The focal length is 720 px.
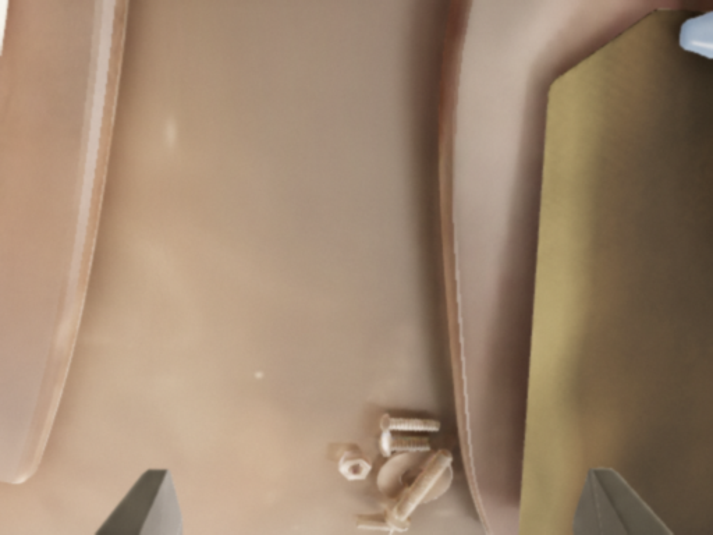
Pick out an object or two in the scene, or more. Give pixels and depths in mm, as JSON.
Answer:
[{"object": "short bolt", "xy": [390, 446], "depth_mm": 206}, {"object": "long bolt", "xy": [403, 509], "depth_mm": 219}, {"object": "hex nut", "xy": [343, 468], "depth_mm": 213}]

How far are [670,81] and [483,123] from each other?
37mm

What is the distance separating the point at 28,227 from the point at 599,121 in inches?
4.92

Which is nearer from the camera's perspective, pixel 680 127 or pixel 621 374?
pixel 680 127

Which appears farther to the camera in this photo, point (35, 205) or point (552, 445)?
point (552, 445)

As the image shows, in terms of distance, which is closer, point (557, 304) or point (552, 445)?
point (557, 304)

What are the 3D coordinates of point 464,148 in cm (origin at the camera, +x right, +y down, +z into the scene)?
(2.3, -2.6, 15.7)

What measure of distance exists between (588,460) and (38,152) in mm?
155

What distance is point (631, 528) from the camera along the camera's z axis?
8.4 cm

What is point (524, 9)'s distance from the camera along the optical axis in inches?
5.61

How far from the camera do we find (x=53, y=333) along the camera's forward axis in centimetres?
17.5

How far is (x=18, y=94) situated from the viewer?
144mm

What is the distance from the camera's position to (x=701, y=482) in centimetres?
19.3

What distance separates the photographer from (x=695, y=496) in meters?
0.196

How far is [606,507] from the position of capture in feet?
0.298

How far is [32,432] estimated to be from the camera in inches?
7.52

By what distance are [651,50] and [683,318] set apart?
0.064 meters

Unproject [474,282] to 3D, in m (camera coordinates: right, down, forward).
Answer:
(0.029, 0.004, 0.176)
